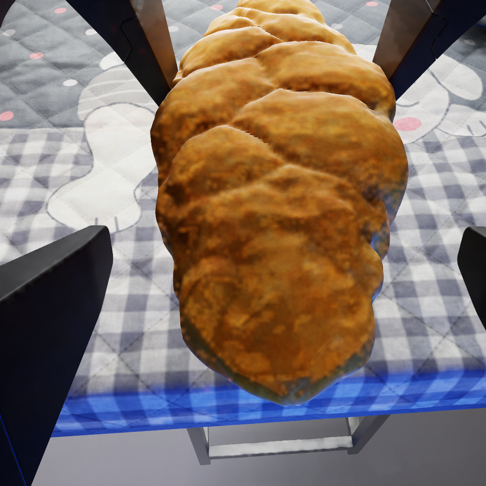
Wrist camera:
Counting only the direction the gripper points, the orange braided bread @ (269, 91) is ahead of the jaw tips by 5.5 cm.
The TCP must translate sideways to align with the orange braided bread @ (269, 91), by 0.2 cm to the left.
The TCP reaches the spot at (173, 23) after a tool-frame translation of 6.9 cm to the left, 3.4 cm up and 30.6 cm forward.
